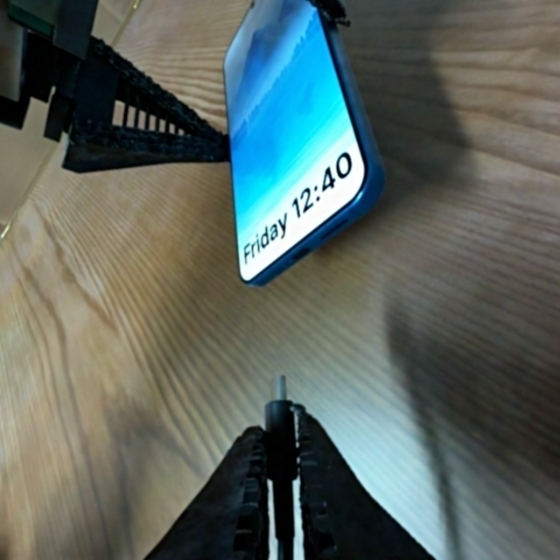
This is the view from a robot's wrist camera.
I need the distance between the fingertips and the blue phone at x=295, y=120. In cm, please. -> Estimated at 11.1 centimetres.
